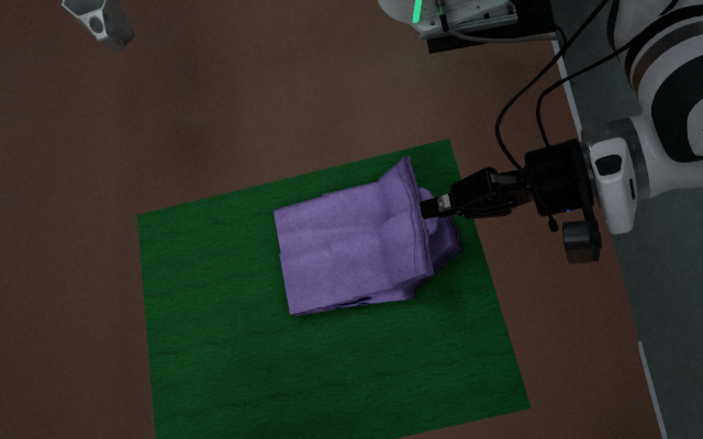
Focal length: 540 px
Question: Depth of the folded purple cloth at (317, 235) from the viewer in inches?
Answer: 27.9

Question: What's the extra depth of pixel (406, 11) beyond pixel (158, 345) in inches?
Answer: 6.9

Question: Please determine how far apart the folded purple cloth at (317, 235) and pixel (278, 189) are. (in inches)
Answer: 3.9

Question: How far does pixel (378, 423) lie from the point of view of this shot in inches?
Answer: 25.4

